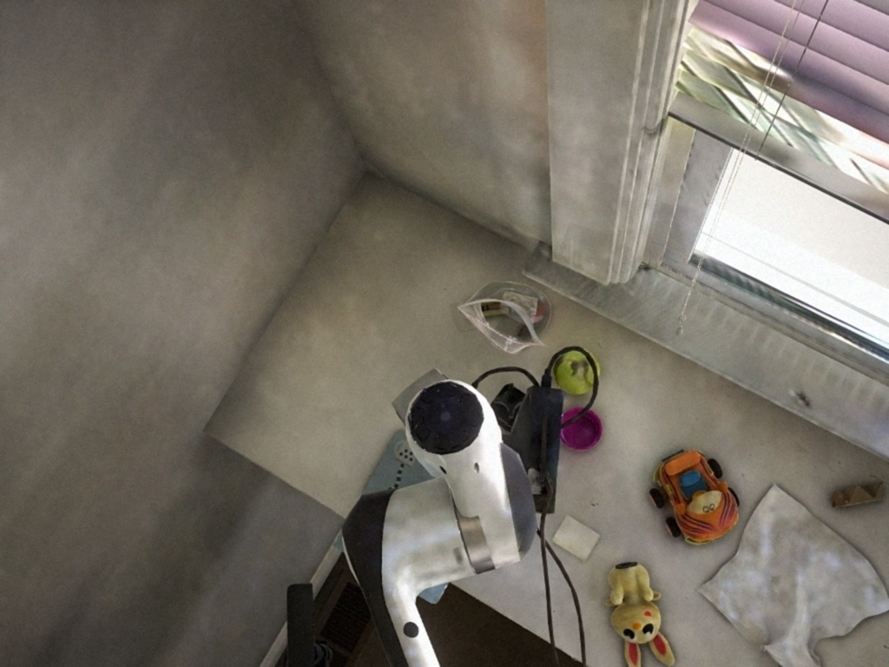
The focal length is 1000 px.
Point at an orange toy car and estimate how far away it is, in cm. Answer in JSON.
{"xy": [707, 497], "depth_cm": 126.4}
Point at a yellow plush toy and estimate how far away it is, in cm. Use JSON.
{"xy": [631, 625], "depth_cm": 125.2}
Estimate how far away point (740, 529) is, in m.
1.32
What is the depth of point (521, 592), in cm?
132.6
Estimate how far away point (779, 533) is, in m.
1.30
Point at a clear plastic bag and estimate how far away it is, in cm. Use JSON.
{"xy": [524, 307], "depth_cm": 137.7}
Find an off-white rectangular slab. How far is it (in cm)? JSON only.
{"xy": [580, 537], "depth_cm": 133.4}
